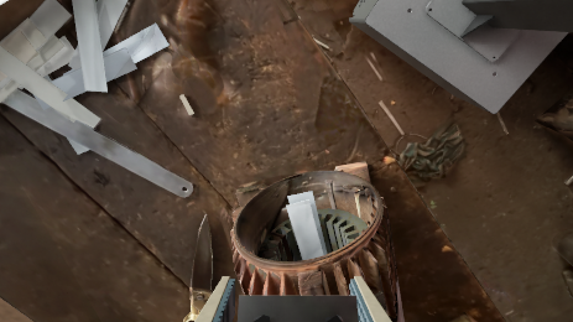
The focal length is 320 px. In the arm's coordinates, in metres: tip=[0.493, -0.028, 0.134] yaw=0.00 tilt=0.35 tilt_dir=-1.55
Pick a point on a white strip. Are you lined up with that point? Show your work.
White strip: at (306, 245)
Where the gripper would land: (289, 153)
Offset right in the image ≈ 0.018 m
Offset up in the image ≈ -0.079 m
Image right, in the arm's axes = (cos(yaw), sin(yaw)) = (cos(0.00), sin(0.00)) = (1.000, 0.000)
Image up, in the arm's axes = (-sin(yaw), cos(yaw)) = (0.000, 1.000)
Move = offset right × image right + offset up × image up = 0.018 × (1.000, 0.000) + (-0.079) × (0.000, 1.000) = (0.018, -0.079) m
Target = tip + move = (0.493, -0.028) + (0.018, -0.079) = (0.511, -0.107) m
Distance to move = √(0.018² + (-0.079)²) = 0.081 m
Lined up (within 0.02 m)? 0.081 ≥ 0.02, so no
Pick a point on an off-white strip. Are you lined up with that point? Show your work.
Off-white strip: at (20, 67)
Where the gripper would land: (289, 153)
Offset right in the image ≈ -0.275 m
Offset up in the image ≈ 0.100 m
Image right, in the arm's axes = (cos(yaw), sin(yaw)) = (cos(0.00), sin(0.00)) = (1.000, 0.000)
Image up, in the arm's axes = (-sin(yaw), cos(yaw)) = (0.000, 1.000)
Move = offset right × image right + offset up × image up = -0.275 × (1.000, 0.000) + 0.100 × (0.000, 1.000) = (-0.275, 0.100) m
Target = tip + move = (0.493, -0.028) + (-0.275, 0.100) = (0.218, 0.072) m
Distance to move = √((-0.275)² + 0.100²) = 0.293 m
Lined up (within 0.02 m)? 0.293 ≥ 0.02, so no
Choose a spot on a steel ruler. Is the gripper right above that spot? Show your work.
Steel ruler: at (55, 119)
Where the gripper would land: (289, 153)
Offset right in the image ≈ -0.255 m
Offset up in the image ≈ 0.043 m
Image right, in the arm's axes = (cos(yaw), sin(yaw)) = (cos(0.00), sin(0.00)) = (1.000, 0.000)
Image up, in the arm's axes = (-sin(yaw), cos(yaw)) = (0.000, 1.000)
Move = offset right × image right + offset up × image up = -0.255 × (1.000, 0.000) + 0.043 × (0.000, 1.000) = (-0.255, 0.043) m
Target = tip + move = (0.493, -0.028) + (-0.255, 0.043) = (0.238, 0.015) m
Distance to move = √((-0.255)² + 0.043²) = 0.259 m
Lined up (within 0.02 m)? 0.259 ≥ 0.02, so no
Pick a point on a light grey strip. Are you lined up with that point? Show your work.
Light grey strip: at (107, 14)
Where the gripper would land: (289, 153)
Offset right in the image ≈ -0.179 m
Offset up in the image ≈ 0.151 m
Image right, in the arm's axes = (cos(yaw), sin(yaw)) = (cos(0.00), sin(0.00)) = (1.000, 0.000)
Image up, in the arm's axes = (-sin(yaw), cos(yaw)) = (0.000, 1.000)
Move = offset right × image right + offset up × image up = -0.179 × (1.000, 0.000) + 0.151 × (0.000, 1.000) = (-0.179, 0.151) m
Target = tip + move = (0.493, -0.028) + (-0.179, 0.151) = (0.314, 0.123) m
Distance to move = √((-0.179)² + 0.151²) = 0.234 m
Lined up (within 0.02 m)? 0.234 ≥ 0.02, so no
